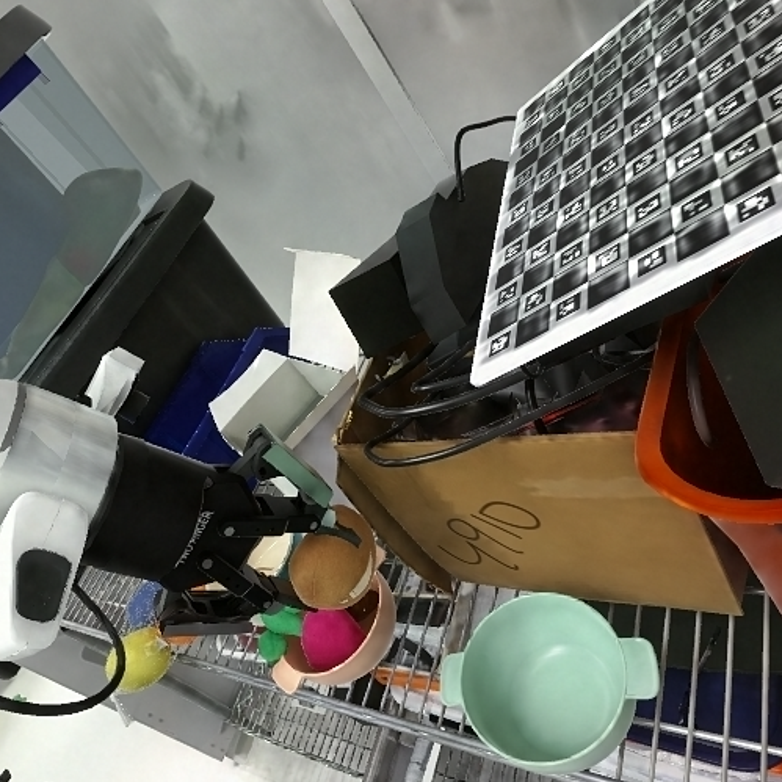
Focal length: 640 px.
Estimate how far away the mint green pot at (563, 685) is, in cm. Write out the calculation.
Real span ~ 12.0 cm
Opposite edges: (495, 751), (598, 612)
Span in the image = sqrt((598 - 495)**2 + (751 - 612)**2) = 173 px
Depth = focal length * real span / span in the image = 640 * 12.0 / 173 = 44.4 cm
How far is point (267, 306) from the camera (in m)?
1.099
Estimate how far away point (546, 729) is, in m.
0.464
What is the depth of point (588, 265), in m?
0.297
